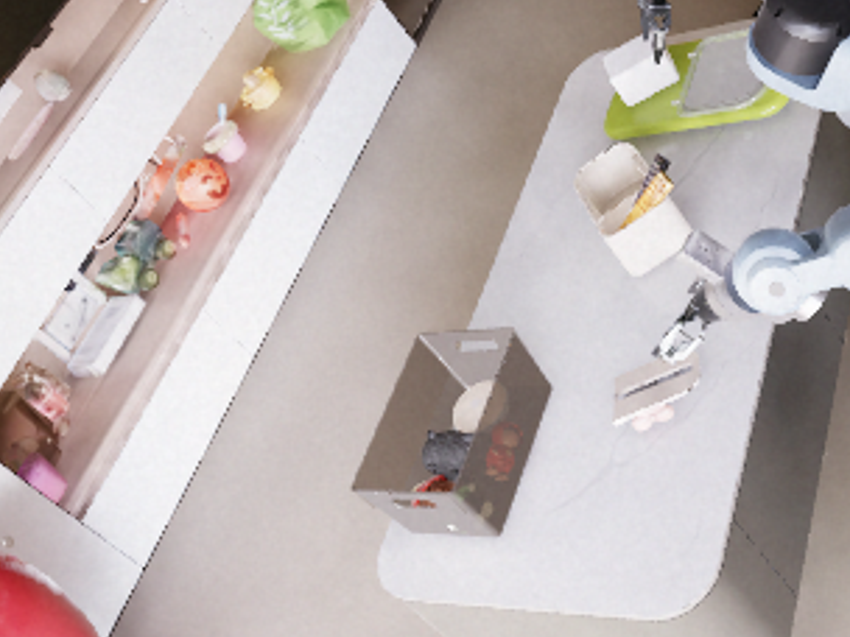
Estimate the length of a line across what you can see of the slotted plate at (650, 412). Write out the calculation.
Real size: about 14.3 cm
Edge pixels: (612, 410), (701, 372)
Size in pixels = sqrt((701 - 612)^2 + (410 - 372)^2) = 97 px
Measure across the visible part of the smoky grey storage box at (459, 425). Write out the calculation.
Real size: about 33.0 cm
Edge pixels: (417, 533), (499, 327)
Size in pixels = sqrt((499 - 417)^2 + (533 - 327)^2) = 222 px
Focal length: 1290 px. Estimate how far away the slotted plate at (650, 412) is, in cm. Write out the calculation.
Depth = focal length * real size / size in pixels = 1290 * 14.3 / 97 = 190.2 cm
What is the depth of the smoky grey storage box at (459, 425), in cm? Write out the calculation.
Depth = focal length * real size / size in pixels = 1290 * 33.0 / 222 = 191.8 cm
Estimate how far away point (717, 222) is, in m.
2.105
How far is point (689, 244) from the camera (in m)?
1.505
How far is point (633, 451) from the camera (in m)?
1.865
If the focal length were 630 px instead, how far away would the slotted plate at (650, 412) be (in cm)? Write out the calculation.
Depth = focal length * real size / size in pixels = 630 * 14.3 / 97 = 92.9 cm
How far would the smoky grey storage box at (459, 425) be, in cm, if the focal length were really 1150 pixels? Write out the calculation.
Depth = focal length * real size / size in pixels = 1150 * 33.0 / 222 = 170.9 cm
